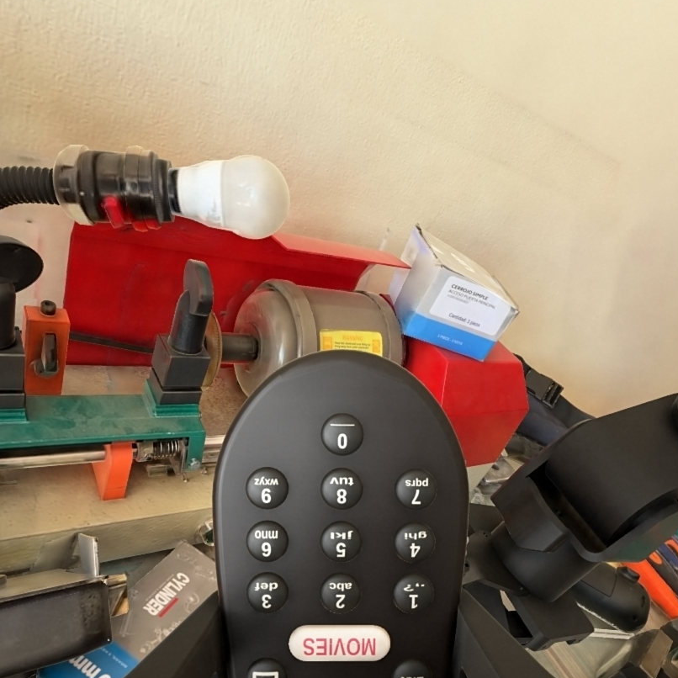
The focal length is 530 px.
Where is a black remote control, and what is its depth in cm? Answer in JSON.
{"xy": [344, 638], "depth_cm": 9.4}
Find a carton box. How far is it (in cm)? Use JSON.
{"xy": [434, 292], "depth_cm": 44.6}
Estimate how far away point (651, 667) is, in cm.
45.4
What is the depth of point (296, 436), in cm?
9.1
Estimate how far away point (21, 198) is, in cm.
30.0
